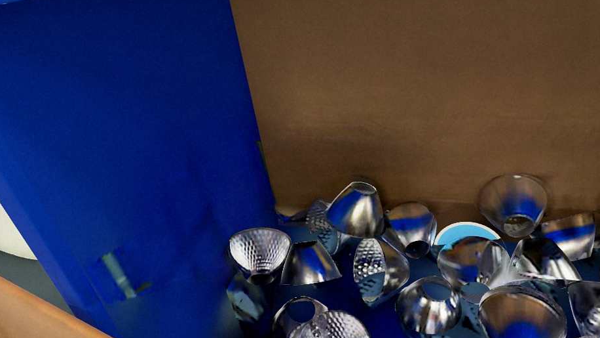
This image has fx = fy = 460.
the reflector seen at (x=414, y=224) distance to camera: 545 millimeters.
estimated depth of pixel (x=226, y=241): 524 millimeters.
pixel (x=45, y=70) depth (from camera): 289 millimeters.
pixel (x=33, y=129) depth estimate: 284 millimeters.
